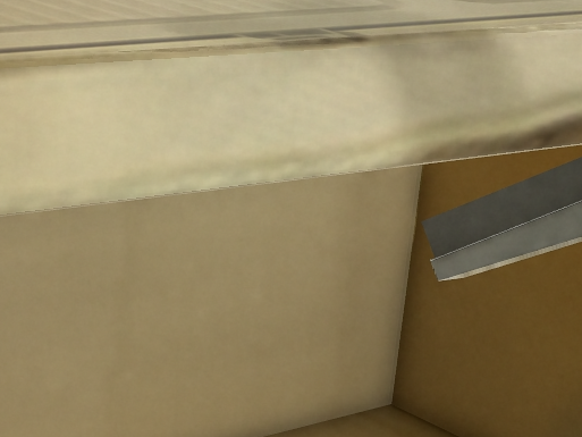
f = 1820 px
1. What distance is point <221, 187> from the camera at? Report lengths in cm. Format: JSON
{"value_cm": 42.0}
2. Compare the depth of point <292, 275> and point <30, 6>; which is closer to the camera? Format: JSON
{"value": "point <30, 6>"}
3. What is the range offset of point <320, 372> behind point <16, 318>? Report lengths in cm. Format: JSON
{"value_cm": 13.2}
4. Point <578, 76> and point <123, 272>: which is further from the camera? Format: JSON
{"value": "point <123, 272>"}
